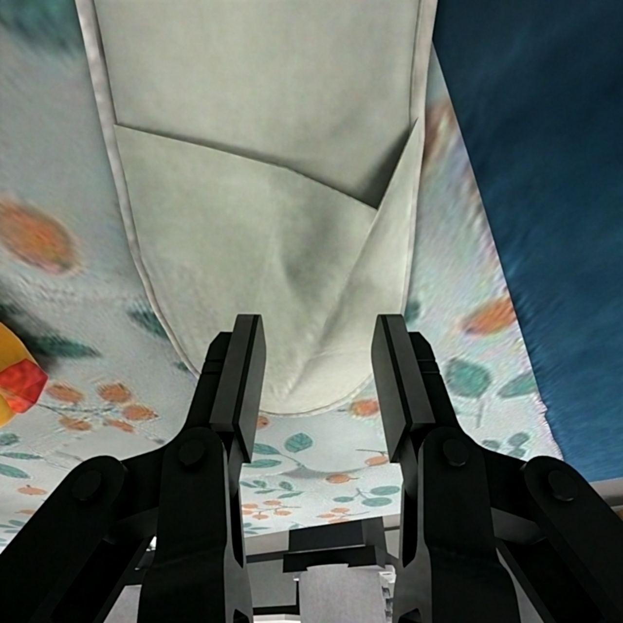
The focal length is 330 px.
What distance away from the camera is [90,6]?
0.08m

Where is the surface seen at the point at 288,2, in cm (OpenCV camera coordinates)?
(-0.5, -7.1, 7.7)

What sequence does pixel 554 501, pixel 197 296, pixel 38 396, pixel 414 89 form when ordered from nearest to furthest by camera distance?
pixel 554 501
pixel 414 89
pixel 197 296
pixel 38 396

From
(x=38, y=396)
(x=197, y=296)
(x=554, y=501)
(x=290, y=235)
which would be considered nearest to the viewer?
(x=554, y=501)

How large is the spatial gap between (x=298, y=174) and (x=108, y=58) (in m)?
0.06

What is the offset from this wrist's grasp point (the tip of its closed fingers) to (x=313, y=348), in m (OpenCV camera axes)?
(-0.002, 0.004, 0.032)

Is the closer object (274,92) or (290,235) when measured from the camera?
(274,92)

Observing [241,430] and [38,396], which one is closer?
[241,430]

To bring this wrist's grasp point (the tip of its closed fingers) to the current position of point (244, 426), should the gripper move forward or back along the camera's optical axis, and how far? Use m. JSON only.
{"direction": "back", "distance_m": 0.024}

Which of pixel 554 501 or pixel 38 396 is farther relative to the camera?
pixel 38 396

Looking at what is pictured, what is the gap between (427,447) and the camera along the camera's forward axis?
0.07m

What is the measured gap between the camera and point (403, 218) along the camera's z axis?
0.365 ft

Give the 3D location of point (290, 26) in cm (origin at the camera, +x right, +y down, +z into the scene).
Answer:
(-0.5, -6.8, 8.0)

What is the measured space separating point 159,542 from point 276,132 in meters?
0.10

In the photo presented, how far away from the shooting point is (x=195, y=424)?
3.06 inches

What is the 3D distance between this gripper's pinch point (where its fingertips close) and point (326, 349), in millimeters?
38

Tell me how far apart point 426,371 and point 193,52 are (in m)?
0.10

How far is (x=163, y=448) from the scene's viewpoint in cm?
7.4

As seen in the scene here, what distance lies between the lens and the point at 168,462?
0.219 feet

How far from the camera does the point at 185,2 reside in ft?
0.25

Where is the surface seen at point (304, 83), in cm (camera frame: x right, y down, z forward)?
(-0.2, -6.0, 8.8)

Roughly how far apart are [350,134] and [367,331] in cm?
7.8

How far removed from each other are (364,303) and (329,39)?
81 millimetres

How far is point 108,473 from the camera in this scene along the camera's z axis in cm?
6.5

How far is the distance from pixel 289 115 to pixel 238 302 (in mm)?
72

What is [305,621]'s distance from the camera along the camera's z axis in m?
0.54

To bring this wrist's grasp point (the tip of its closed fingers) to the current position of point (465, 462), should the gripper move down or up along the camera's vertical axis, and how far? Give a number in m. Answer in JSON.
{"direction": "down", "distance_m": 0.019}
